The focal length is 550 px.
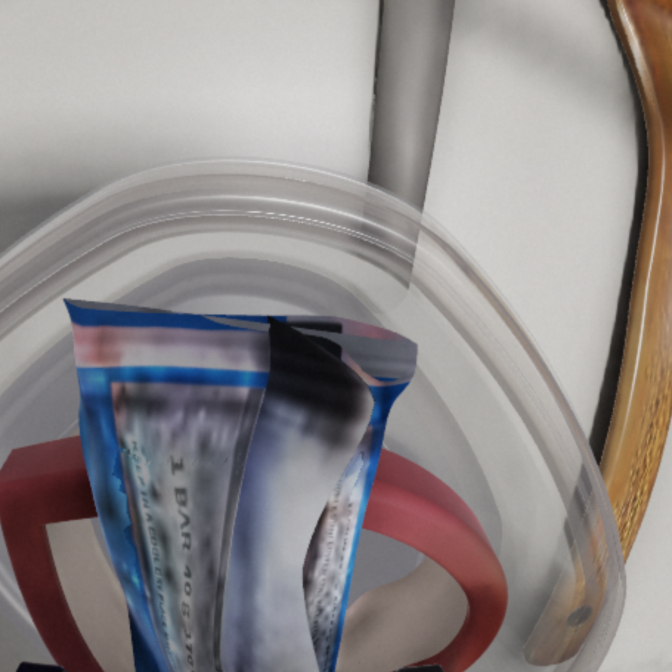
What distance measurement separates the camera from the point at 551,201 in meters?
0.135

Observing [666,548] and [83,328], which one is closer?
[83,328]

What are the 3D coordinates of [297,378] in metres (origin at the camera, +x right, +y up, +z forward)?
(-0.005, -0.006, 0.074)

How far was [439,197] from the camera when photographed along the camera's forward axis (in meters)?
0.130

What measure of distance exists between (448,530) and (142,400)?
6.1 centimetres

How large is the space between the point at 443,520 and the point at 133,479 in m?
0.057

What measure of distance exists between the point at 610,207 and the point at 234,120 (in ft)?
0.337

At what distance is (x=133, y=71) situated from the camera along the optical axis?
0.368ft

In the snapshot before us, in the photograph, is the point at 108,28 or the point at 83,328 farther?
the point at 108,28

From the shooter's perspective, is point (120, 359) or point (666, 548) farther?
point (666, 548)

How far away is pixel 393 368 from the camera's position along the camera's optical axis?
0.251 ft

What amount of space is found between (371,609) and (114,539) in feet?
0.288

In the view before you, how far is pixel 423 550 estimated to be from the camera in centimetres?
9.7

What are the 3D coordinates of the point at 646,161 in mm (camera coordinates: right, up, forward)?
(92, 50, 137)

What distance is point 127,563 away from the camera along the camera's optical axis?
0.076m

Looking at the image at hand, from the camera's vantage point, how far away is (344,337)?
7.5cm

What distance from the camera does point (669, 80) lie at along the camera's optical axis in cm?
12.5

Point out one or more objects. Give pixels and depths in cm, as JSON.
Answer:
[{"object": "blue packet", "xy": [234, 499], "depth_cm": 7.2}, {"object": "metal utensil", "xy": [402, 154], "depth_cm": 12.1}]
